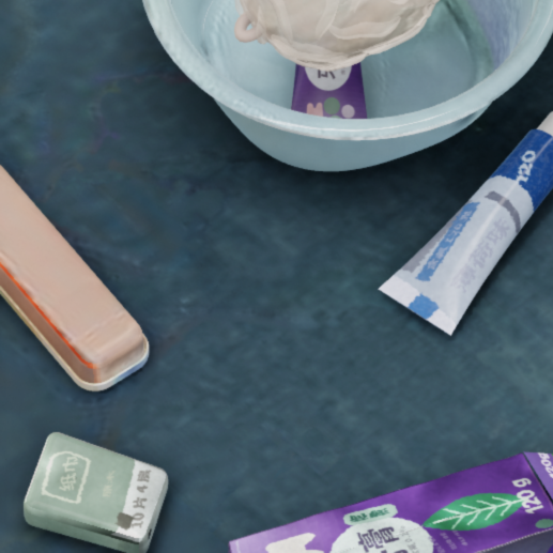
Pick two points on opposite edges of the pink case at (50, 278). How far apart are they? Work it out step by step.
True span: about 4.7 cm
Opposite edges: (18, 306), (79, 254)
Span in pixels = sqrt((79 - 18)^2 + (306 - 254)^2) = 80 px
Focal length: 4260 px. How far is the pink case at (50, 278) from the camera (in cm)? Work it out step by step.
Distance from the camera = focal length * true span / span in pixels = 4260 * 4.7 / 80 = 250.3 cm
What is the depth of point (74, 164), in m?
2.598
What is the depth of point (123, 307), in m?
2.514
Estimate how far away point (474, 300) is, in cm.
256.3
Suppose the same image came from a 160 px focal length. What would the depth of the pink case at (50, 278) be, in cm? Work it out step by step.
Distance from the camera = focal length * true span / span in pixels = 160 * 4.7 / 80 = 9.4 cm
